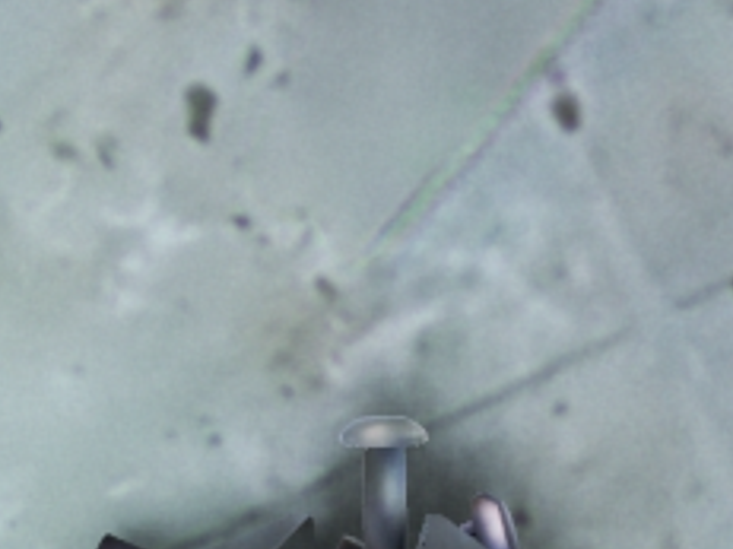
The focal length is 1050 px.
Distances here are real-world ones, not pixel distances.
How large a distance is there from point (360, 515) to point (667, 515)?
36 millimetres

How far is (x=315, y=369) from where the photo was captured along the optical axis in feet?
0.393

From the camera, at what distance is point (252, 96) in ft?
0.383

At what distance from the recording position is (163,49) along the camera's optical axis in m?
0.117

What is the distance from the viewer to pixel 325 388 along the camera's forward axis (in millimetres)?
120

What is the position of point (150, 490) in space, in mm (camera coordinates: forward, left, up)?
(123, 25, -25)

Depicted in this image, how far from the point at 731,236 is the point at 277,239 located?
0.050 meters

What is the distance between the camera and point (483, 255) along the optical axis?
11.7cm

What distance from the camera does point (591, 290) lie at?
0.116 metres

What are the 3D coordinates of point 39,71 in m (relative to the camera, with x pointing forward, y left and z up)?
(0.118, 0.035, 0.022)

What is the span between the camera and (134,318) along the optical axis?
121mm

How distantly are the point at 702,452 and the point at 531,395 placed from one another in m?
0.021

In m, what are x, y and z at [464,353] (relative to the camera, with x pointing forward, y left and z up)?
(0.118, -0.011, -0.009)

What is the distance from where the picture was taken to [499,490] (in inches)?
4.72

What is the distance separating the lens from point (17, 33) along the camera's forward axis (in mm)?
118
